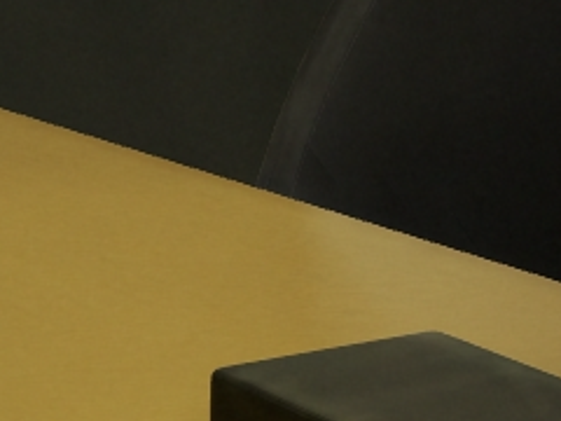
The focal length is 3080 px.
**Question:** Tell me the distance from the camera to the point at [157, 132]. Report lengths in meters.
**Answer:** Around 1.75 m.

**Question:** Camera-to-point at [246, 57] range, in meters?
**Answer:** Around 1.77 m.

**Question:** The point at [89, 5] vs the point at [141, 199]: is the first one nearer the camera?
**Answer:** No.

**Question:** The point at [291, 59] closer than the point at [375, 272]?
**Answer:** No.

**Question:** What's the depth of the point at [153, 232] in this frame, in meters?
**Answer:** Around 0.79 m.

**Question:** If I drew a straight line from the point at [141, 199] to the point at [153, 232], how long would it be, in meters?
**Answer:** Around 0.04 m.

